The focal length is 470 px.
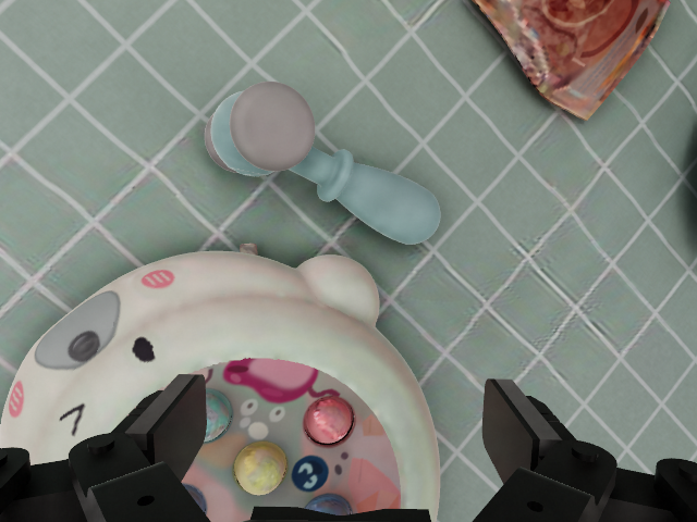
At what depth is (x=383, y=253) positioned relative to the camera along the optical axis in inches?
10.46

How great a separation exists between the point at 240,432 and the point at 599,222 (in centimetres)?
24.5

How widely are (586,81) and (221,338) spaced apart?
0.249m

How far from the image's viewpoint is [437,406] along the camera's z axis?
27.8 centimetres

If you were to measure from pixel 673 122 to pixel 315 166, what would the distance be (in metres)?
0.245

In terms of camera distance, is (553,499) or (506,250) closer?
(553,499)

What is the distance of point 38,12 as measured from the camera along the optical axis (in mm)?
222

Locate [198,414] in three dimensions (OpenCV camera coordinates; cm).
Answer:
(-4.4, 4.5, 13.7)

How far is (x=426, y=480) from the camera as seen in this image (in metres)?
0.229

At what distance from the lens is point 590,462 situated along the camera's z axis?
9.5cm

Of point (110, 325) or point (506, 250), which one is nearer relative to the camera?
point (110, 325)

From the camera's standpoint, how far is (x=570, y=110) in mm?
278

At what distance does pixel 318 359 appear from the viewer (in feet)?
0.692

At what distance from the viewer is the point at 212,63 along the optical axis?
240 millimetres

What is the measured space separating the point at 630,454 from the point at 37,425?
34.3 centimetres

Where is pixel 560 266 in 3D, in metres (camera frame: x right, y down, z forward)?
(0.131, 0.004, 0.291)

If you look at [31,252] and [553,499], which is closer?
[553,499]
